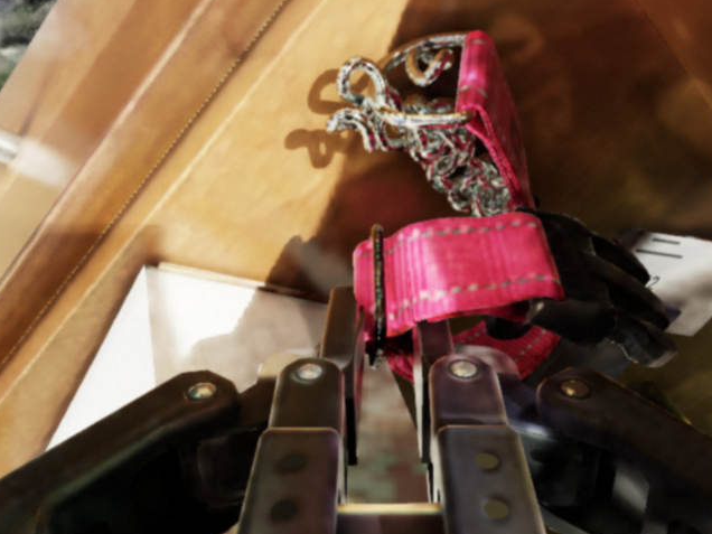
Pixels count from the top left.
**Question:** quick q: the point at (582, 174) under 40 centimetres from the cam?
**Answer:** yes

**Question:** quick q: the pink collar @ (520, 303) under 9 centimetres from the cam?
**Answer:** no

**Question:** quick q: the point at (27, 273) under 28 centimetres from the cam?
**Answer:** yes

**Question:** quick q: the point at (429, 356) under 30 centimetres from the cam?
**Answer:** yes

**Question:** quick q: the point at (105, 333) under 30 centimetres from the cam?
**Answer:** yes

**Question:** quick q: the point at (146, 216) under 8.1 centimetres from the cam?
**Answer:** no

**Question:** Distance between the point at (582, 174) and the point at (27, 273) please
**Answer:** about 17.4 centimetres

